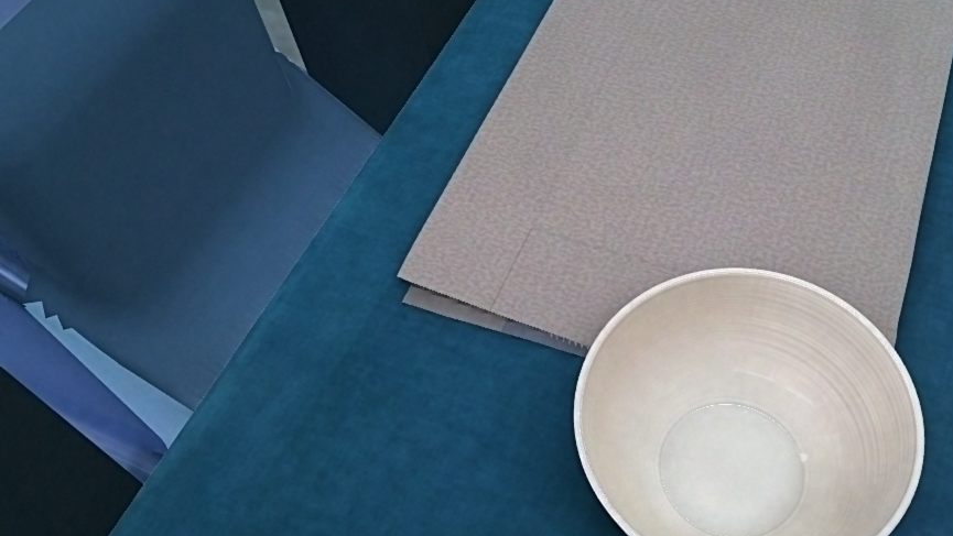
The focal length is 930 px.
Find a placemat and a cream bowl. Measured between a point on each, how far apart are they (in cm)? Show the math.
Placemat: pixel (675, 21), depth ≈ 50.2 cm
Cream bowl: pixel (799, 417), depth ≈ 36.6 cm
Offset across the image ≈ 19.5 cm
Depth offset = 50.2 − 36.6 = 13.6 cm
Straight-line distance = √(offset across the image² + depth offset²) = √(19.5² + 13.6²) = 23.8 cm
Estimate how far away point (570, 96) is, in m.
0.475
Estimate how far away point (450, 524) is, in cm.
36.1
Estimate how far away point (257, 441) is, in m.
0.384
